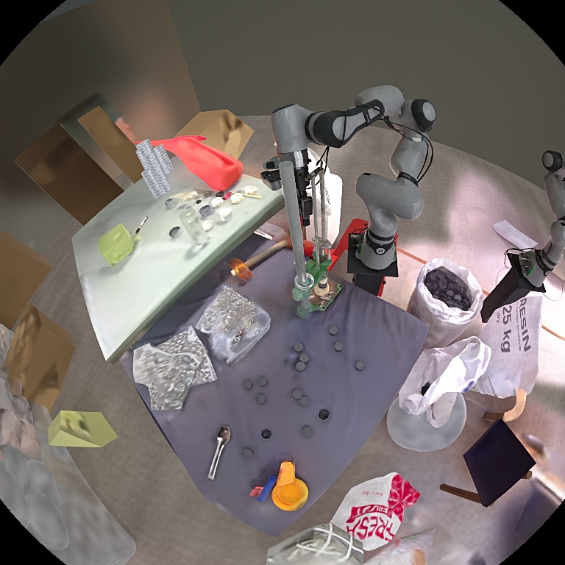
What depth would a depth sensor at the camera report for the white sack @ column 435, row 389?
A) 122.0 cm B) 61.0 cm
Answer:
B
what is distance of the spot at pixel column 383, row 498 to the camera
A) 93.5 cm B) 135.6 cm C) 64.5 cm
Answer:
C
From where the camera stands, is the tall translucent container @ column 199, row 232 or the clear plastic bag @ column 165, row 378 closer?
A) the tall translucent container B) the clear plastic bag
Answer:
B
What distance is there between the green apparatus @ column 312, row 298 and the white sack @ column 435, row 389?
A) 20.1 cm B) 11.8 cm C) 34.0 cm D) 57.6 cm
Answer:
D
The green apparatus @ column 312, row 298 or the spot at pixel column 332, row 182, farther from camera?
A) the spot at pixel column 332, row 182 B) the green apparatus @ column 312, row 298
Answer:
A
